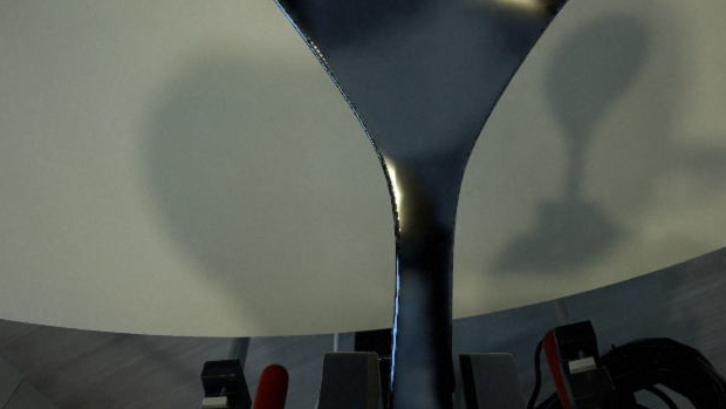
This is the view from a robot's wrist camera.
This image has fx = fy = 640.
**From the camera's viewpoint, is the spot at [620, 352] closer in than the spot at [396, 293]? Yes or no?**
No

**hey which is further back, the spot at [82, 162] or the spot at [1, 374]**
spot at [1, 374]

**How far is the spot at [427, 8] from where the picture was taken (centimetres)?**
6.1

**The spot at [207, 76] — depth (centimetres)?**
27.9

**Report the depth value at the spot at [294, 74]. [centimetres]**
27.7

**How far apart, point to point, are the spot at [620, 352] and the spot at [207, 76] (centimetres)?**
39.0

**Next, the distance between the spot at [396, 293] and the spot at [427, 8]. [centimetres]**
3.1

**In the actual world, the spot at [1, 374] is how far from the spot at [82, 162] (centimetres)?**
134.7

